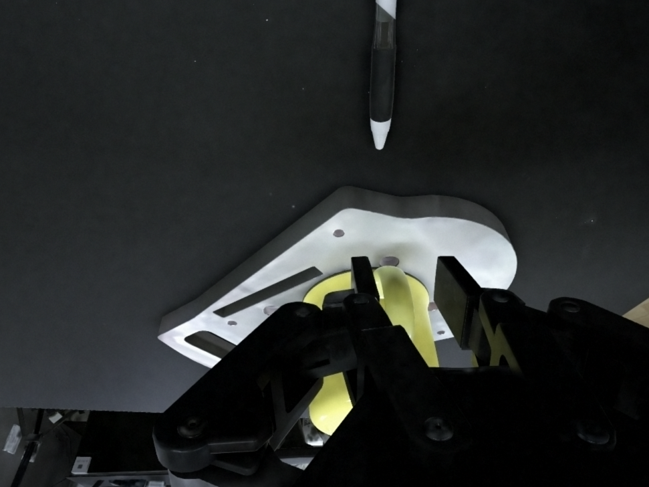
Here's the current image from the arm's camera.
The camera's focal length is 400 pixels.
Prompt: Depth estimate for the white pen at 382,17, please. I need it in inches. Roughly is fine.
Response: 6

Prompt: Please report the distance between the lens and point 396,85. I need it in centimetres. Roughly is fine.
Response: 19

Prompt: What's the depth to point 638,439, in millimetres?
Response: 77

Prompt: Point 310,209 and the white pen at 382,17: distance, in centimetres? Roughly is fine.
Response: 12

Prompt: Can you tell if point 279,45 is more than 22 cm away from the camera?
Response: No

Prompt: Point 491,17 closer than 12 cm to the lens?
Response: No

